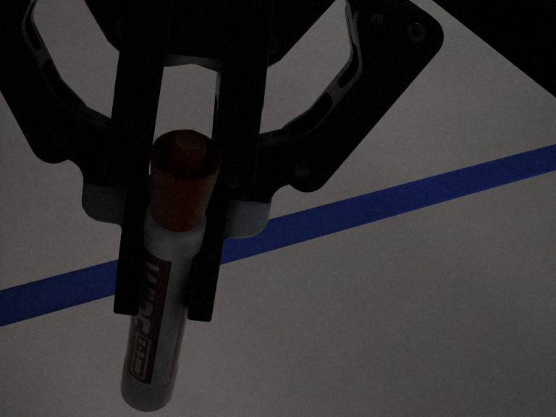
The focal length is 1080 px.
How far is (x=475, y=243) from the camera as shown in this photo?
646mm

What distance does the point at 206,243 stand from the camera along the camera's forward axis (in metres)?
0.306

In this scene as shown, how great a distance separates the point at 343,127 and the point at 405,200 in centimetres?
37.6

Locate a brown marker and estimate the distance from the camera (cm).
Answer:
(162, 276), 30.7 cm

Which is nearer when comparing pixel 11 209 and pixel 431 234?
pixel 11 209

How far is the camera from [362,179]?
2.216ft

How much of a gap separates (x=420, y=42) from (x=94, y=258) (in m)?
0.324

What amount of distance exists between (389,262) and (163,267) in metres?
0.328

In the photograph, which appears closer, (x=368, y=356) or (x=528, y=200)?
(x=368, y=356)

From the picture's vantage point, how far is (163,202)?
0.285 m

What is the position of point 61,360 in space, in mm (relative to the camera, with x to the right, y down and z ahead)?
(-103, 72, 517)

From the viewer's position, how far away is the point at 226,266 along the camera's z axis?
590 millimetres

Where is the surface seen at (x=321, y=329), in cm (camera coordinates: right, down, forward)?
(2.3, 6.3, 56.6)

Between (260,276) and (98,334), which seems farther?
(260,276)

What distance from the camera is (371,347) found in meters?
0.562

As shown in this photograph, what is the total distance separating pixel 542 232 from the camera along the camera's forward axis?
2.189 ft

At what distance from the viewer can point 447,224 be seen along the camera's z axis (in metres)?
0.656

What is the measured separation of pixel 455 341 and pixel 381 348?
43 mm
